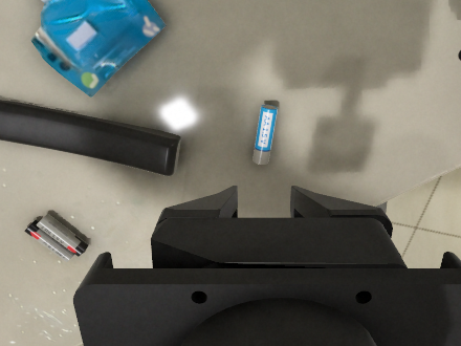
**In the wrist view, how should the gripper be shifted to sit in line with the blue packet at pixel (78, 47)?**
0.135 metres left, 0.063 metres up.

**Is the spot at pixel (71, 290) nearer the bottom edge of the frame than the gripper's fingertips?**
Yes.

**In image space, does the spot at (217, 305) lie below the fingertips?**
Yes.

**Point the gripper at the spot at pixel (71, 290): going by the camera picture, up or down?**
Down.

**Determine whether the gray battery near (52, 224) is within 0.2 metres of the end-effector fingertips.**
No.

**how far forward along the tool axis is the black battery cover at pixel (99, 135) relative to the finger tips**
0.117 metres.

